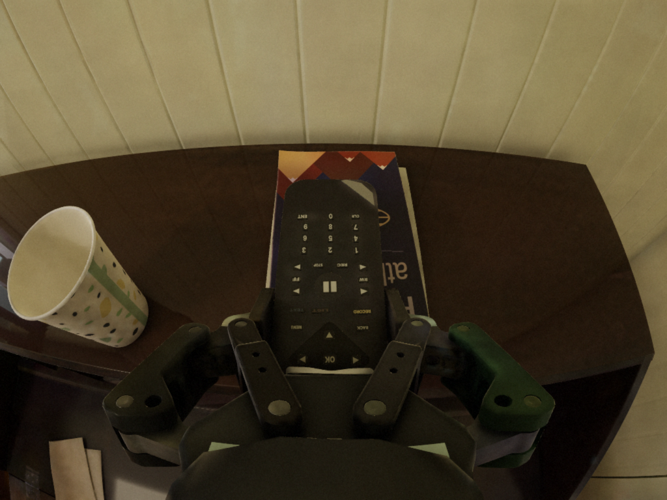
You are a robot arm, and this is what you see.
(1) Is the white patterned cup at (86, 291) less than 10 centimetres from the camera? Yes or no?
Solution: No
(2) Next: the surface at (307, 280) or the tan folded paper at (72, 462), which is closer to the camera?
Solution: The surface at (307, 280) is closer.
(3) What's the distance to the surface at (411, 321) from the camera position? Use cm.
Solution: Depth: 13.7 centimetres.
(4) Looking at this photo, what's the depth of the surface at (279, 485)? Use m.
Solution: 0.042 metres, roughly.
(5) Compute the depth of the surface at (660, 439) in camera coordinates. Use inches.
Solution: Depth: 18.1 inches.
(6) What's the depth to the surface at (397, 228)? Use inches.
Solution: Its depth is about 10.2 inches.
